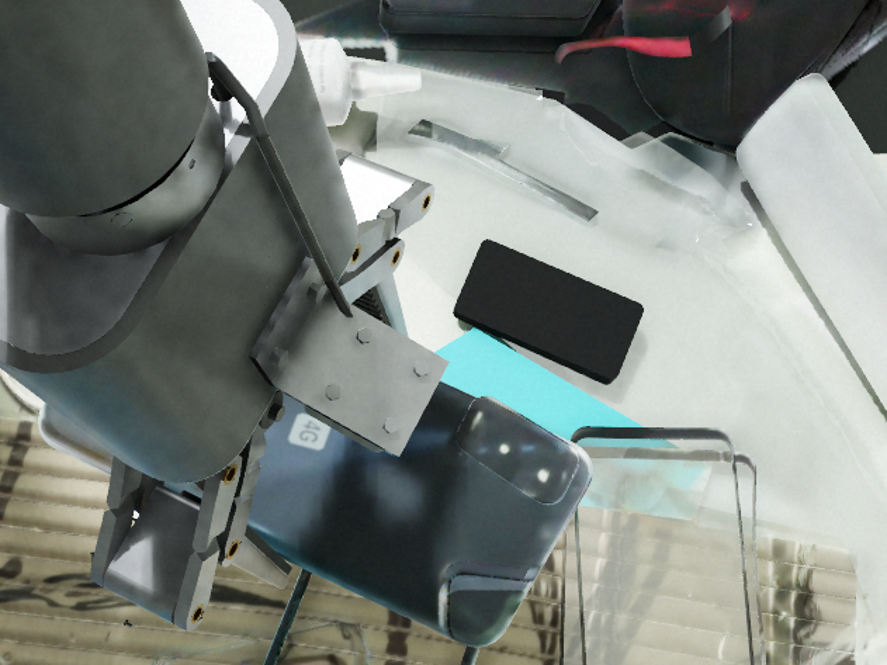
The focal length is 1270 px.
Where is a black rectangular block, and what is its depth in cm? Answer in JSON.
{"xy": [541, 319], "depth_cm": 51.6}
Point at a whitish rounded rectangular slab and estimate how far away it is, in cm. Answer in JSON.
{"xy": [876, 260], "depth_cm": 48.2}
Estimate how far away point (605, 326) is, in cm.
51.5
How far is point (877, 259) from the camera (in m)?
0.481
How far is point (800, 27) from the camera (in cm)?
54.5
